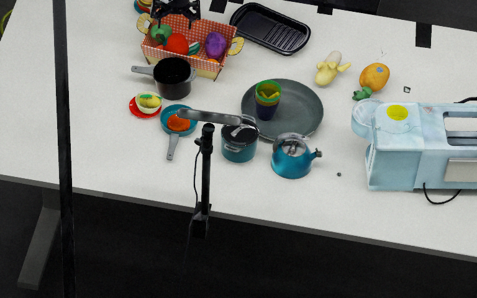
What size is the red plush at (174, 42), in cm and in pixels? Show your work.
True size: about 7.2 cm
Edge pixels: (165, 40), (188, 45)
Size in pixels = sqrt((188 - 165)^2 + (45 - 40)^2) = 24 px
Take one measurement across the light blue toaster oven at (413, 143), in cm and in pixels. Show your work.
True size: about 24.9 cm
Edge pixels: (413, 101), (414, 188)
Size in pixels = sqrt((414 - 413)^2 + (188 - 101)^2) = 87 px
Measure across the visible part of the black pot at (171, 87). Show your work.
True size: about 11.3 cm
Edge pixels: (156, 84), (179, 57)
Size in pixels = sqrt((179 - 156)^2 + (84 - 57)^2) = 35 px
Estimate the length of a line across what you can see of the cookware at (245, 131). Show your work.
True size: about 11.1 cm
Edge pixels: (224, 139), (258, 127)
Size in pixels = sqrt((258 - 224)^2 + (139 - 127)^2) = 36 px
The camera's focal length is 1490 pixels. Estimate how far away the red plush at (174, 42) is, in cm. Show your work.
Distance = focal length * true size / size in pixels = 1490 * 7.2 / 24 = 447.0 cm
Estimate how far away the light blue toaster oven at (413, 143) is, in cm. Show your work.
Distance = focal length * true size / size in pixels = 1490 * 24.9 / 87 = 426.4 cm
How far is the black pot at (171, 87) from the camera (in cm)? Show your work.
Distance = focal length * true size / size in pixels = 1490 * 11.3 / 35 = 481.1 cm
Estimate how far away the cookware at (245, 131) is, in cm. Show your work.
Distance = focal length * true size / size in pixels = 1490 * 11.1 / 36 = 459.4 cm
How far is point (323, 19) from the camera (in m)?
4.799
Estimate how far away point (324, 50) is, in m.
4.706
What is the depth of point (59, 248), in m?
5.084
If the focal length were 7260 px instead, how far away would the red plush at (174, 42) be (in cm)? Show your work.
Distance = focal length * true size / size in pixels = 7260 * 7.2 / 24 = 2178.0 cm
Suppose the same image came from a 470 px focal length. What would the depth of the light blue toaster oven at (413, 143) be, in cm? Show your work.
Distance = focal length * true size / size in pixels = 470 * 24.9 / 87 = 134.5 cm
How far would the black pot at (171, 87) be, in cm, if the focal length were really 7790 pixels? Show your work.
Distance = focal length * true size / size in pixels = 7790 * 11.3 / 35 = 2515.1 cm
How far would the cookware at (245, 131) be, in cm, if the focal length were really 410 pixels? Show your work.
Distance = focal length * true size / size in pixels = 410 * 11.1 / 36 = 126.4 cm
